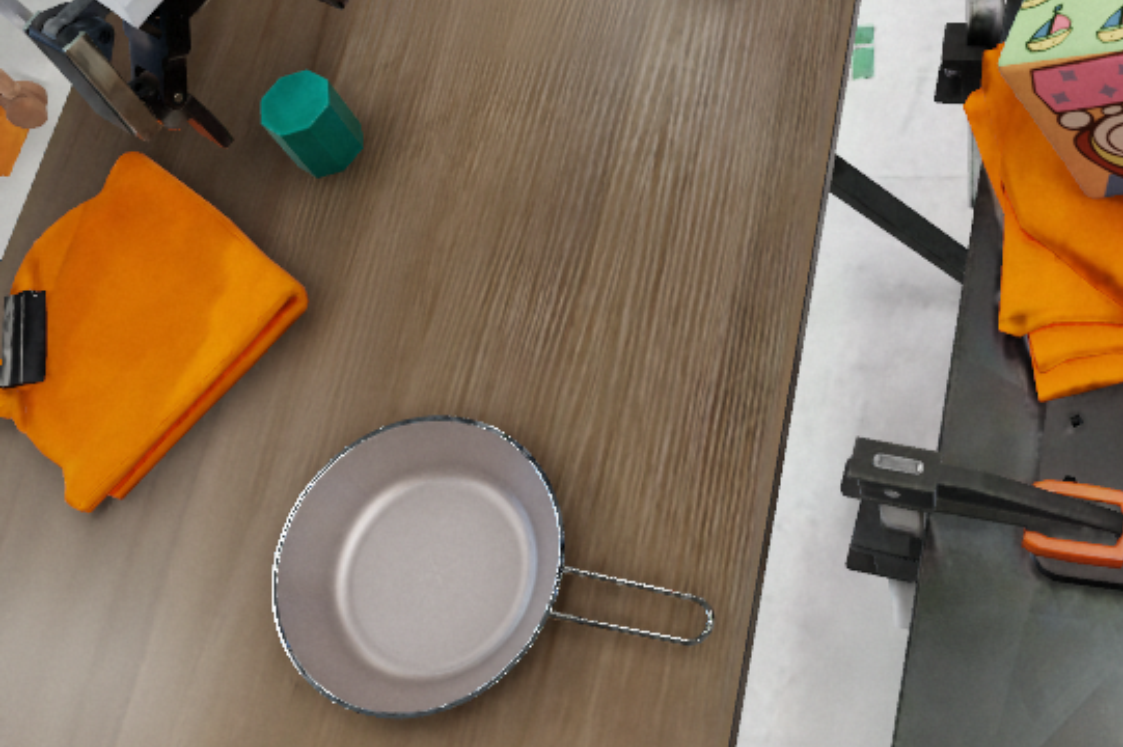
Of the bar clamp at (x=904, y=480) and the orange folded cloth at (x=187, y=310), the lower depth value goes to the bar clamp.
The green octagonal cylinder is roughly 2.1 inches across.
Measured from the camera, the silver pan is 24.2 inches away.
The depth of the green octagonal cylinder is 26.5 inches.
